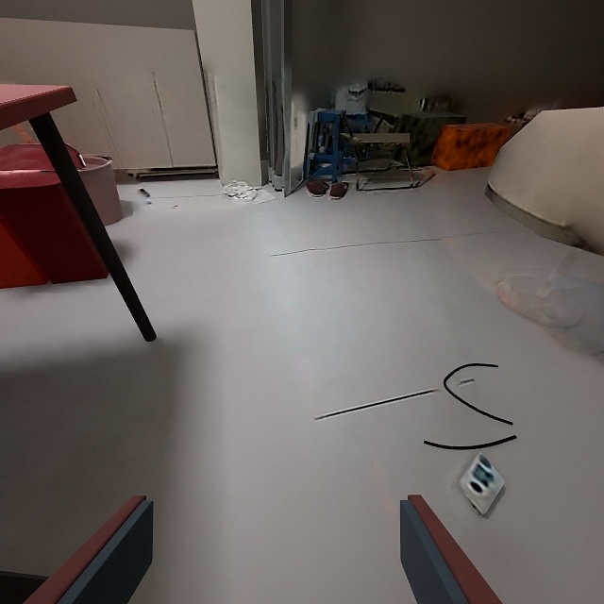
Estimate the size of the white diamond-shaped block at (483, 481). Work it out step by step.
True span: about 9.9 cm
Edge pixels: (466, 496), (496, 471)
Apparent span = sqrt((496 - 466)^2 + (496 - 471)^2) = 39 px
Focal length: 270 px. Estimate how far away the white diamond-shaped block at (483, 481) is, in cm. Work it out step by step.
Depth = focal length * true span / apparent span = 270 * 9.9 / 39 = 68.5 cm
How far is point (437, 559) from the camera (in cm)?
6.6
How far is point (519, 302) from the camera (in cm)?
116.6
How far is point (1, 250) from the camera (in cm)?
105.4
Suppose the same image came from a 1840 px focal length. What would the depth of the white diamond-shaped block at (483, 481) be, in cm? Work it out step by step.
Depth = focal length * true span / apparent span = 1840 * 9.9 / 39 = 467.1 cm
